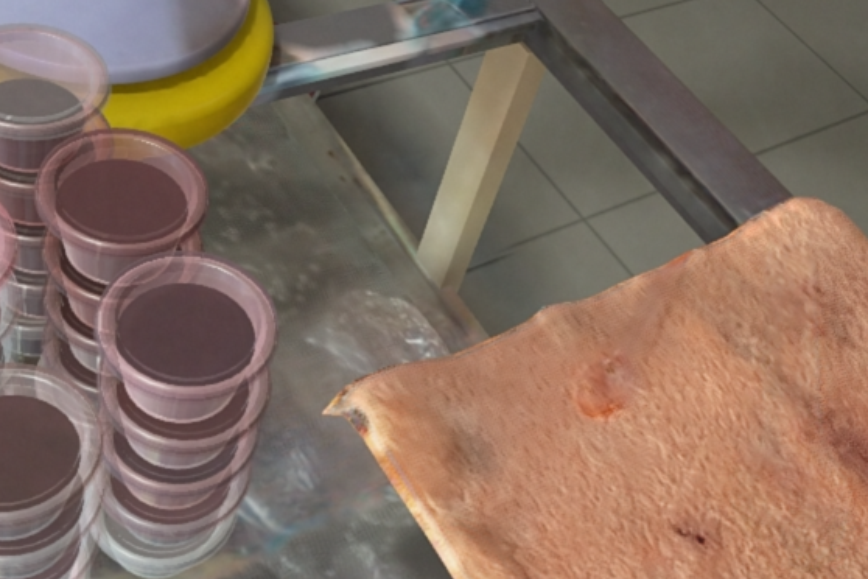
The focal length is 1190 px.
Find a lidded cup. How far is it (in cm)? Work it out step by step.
Pixel: (77, 190)
Edges: (50, 230), (192, 158)
Size in pixels = sqrt((192 - 50)^2 + (230 - 158)^2) = 159 px
Real size ≈ 4.6 cm
Distance from the camera = focal length * real size / size in pixels = 1190 * 4.6 / 159 = 34.4 cm
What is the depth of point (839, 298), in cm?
52.9
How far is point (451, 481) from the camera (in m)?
0.424
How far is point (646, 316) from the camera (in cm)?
49.8
